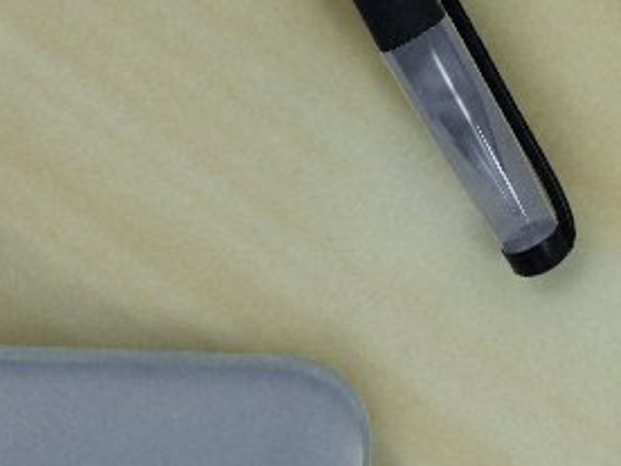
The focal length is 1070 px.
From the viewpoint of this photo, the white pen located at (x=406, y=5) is 14.7 centimeters away.
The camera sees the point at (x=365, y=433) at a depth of 17.4 centimeters.
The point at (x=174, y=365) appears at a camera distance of 17.4 centimeters.
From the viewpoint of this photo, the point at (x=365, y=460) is 17.5 centimeters away.
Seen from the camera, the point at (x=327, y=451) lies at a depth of 15.2 centimeters.
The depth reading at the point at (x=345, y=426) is 16.5 centimeters.
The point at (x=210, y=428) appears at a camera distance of 15.1 centimeters.
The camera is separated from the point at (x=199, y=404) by 15.9 centimeters.
